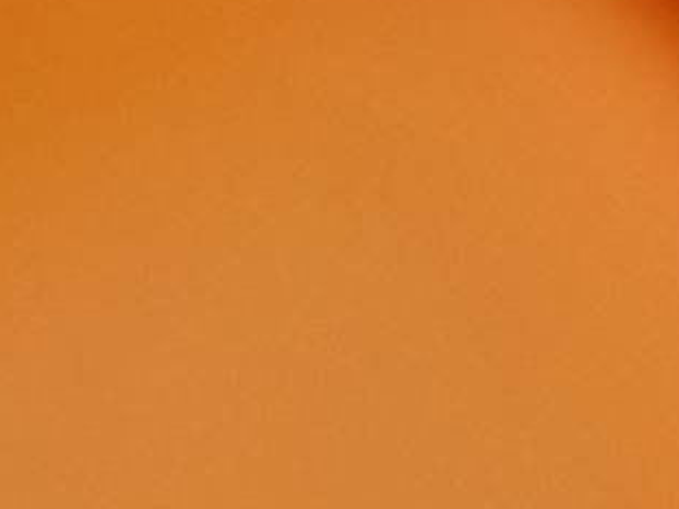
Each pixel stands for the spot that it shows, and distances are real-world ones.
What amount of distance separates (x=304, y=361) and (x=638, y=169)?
13mm

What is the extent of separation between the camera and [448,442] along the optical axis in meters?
0.066

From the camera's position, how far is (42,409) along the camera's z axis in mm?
64

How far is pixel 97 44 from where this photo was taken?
65mm

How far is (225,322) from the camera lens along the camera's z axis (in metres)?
0.065

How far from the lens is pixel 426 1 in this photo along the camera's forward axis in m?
0.068

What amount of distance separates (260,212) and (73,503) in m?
0.011

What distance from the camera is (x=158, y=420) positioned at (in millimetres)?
64

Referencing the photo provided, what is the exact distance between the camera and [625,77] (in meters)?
0.068

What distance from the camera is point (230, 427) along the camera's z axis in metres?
0.064

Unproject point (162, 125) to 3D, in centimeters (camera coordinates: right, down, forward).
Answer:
(-0.6, -0.4, 6.5)

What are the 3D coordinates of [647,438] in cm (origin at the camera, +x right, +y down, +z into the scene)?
(1.0, 0.6, 6.7)

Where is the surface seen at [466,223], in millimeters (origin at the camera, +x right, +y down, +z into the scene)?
(4, -1, 67)

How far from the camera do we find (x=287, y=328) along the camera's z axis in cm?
6.5
